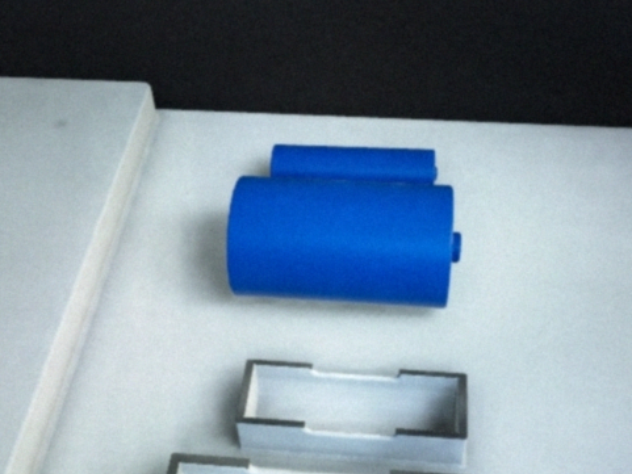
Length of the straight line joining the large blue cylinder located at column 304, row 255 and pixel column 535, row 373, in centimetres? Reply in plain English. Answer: Just about 6.7 cm.
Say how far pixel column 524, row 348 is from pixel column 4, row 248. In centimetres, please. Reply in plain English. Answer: 14.5 cm
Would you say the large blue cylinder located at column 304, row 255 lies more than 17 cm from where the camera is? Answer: Yes
